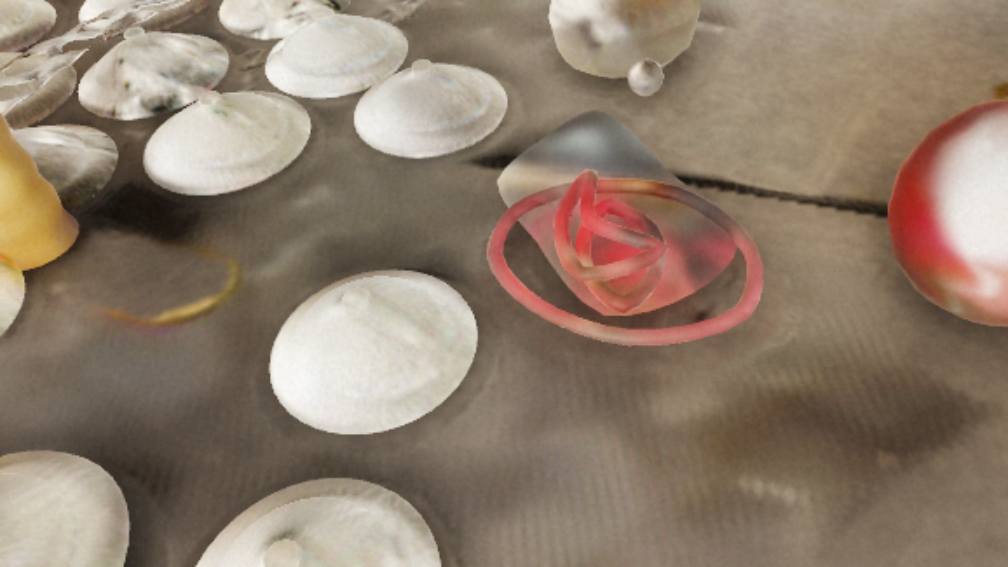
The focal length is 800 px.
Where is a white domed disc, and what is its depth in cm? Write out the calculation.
Position in the image: (403, 370)
Edge pixels: (272, 385), (474, 318)
Size in the image = √((474 − 272)² + (385 − 318)²) = 213 px
Real size ≈ 2.8 cm
Distance from the camera = focal length × real size / size in the image = 800 × 2.8 / 213 = 10.5 cm
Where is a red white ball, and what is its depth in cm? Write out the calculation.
Position in the image: (1001, 232)
Edge pixels: (1001, 99), (1001, 326)
Size in the image = 326 − 99 = 227 px
Real size ≈ 2.7 cm
Distance from the camera = focal length × real size / size in the image = 800 × 2.7 / 227 = 9.5 cm
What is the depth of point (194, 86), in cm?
15.3
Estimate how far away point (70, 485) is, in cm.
9.3
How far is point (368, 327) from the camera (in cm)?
10.2
